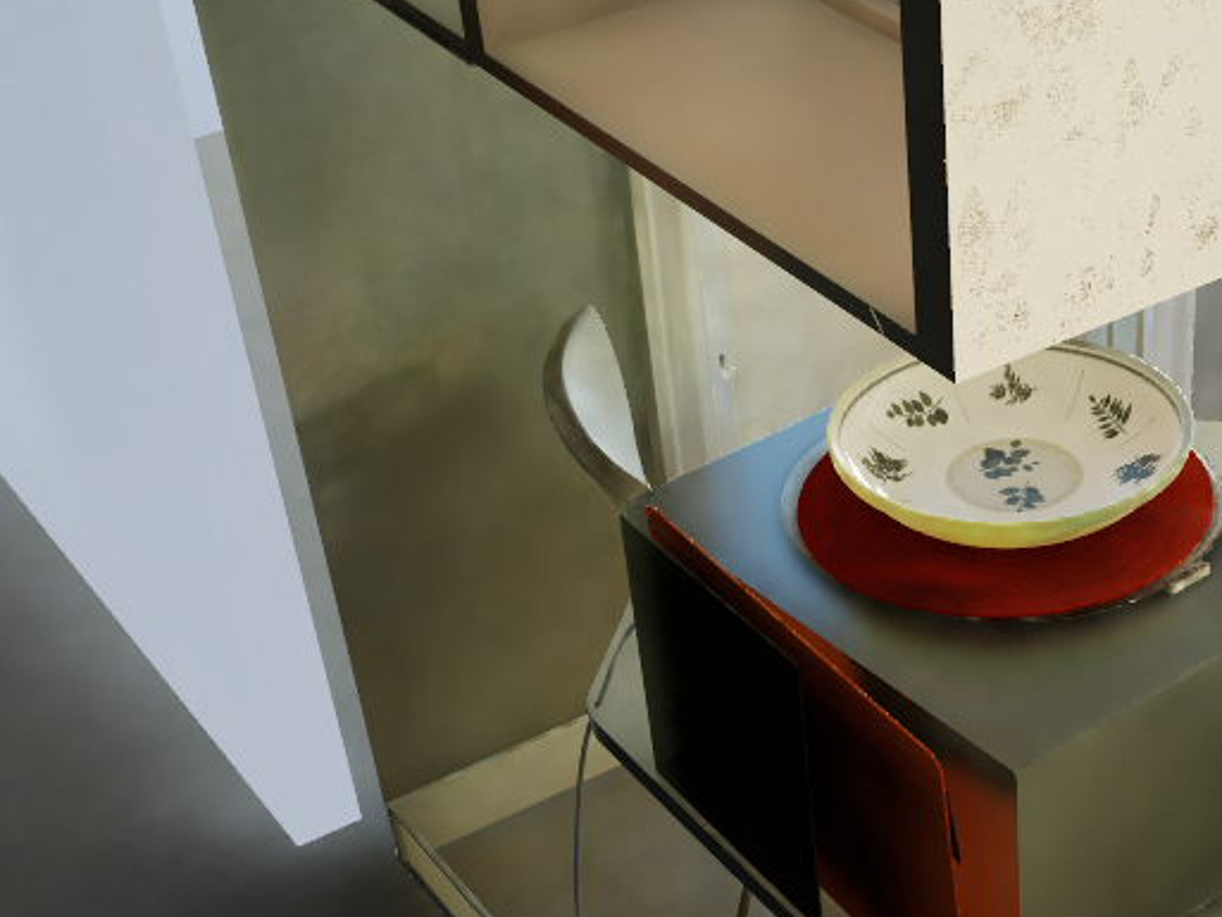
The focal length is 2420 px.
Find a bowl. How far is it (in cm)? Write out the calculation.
Position in the image: (1108, 458)
Edge pixels: (833, 462), (1192, 430)
Apparent size = sqrt((1192 - 833)^2 + (462 - 430)^2) = 360 px
True size: about 32.1 cm
Depth = focal length * true size / apparent size = 2420 * 32.1 / 360 = 215.8 cm
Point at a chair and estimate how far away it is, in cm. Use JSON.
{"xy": [606, 415], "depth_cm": 300.1}
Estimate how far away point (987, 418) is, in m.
2.275
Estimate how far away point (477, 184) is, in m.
2.962
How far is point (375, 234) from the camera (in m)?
2.914
